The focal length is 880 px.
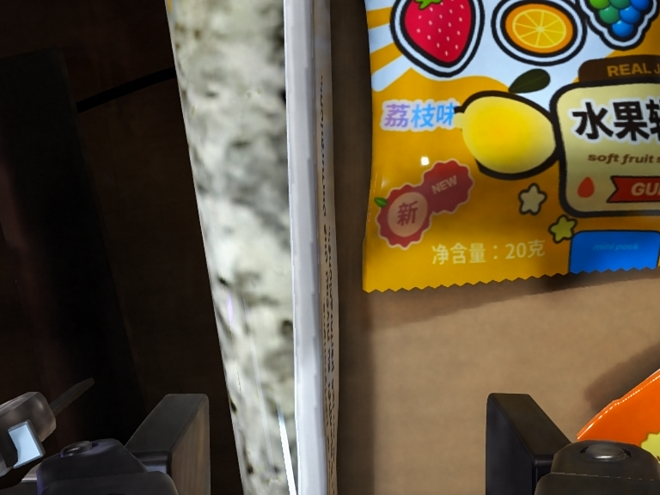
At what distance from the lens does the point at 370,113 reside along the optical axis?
0.694 feet

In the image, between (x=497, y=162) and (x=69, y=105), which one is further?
(x=69, y=105)

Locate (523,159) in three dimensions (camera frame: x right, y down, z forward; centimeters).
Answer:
(4.2, -1.9, 19.1)

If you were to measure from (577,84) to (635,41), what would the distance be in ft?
0.049

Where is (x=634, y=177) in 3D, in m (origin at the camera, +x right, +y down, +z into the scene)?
(0.067, -0.016, 0.195)

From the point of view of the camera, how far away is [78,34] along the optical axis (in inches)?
41.65

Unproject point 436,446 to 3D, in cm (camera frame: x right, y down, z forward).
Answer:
(2.6, 4.9, 21.7)

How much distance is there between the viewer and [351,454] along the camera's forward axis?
217mm

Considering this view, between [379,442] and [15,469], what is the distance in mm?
992

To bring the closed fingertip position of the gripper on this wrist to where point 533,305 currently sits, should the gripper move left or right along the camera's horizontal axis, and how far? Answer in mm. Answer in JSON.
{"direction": "right", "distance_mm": 46}

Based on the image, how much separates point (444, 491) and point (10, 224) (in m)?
0.866

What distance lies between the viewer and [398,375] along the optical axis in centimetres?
21.6

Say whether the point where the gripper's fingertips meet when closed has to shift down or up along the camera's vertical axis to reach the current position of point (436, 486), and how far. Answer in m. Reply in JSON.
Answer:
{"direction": "down", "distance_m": 0.024}

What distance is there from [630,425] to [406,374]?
0.173 feet

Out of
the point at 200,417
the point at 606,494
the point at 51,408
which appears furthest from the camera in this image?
the point at 51,408

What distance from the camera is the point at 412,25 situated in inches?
7.43

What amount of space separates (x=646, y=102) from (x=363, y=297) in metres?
0.078

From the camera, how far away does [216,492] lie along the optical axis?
109.6cm

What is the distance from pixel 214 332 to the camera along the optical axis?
108.2 centimetres

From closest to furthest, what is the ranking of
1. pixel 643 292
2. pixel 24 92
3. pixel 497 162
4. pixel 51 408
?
pixel 497 162, pixel 643 292, pixel 51 408, pixel 24 92

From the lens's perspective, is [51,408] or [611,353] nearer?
[611,353]

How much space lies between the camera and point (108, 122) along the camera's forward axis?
1.065 m

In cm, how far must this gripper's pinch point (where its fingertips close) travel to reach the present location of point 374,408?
6.5

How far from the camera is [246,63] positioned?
8.45 inches

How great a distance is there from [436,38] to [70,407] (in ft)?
2.957

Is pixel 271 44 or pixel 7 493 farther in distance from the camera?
pixel 271 44

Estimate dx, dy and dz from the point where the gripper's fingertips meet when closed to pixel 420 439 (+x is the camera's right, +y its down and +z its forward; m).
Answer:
(0.019, 0.012, 0.065)
